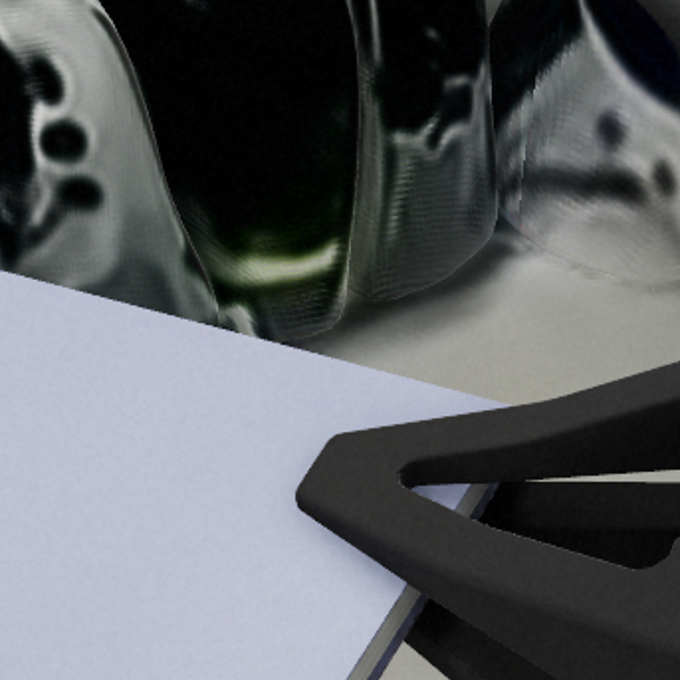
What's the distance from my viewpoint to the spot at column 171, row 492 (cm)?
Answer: 26.2 centimeters.
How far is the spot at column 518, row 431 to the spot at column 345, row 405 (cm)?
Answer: 3.2 centimeters.
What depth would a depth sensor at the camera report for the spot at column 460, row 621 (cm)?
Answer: 24.9 centimeters.
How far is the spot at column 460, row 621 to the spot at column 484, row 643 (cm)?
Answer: 0.5 centimeters.
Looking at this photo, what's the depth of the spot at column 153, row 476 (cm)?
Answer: 26.5 centimeters.
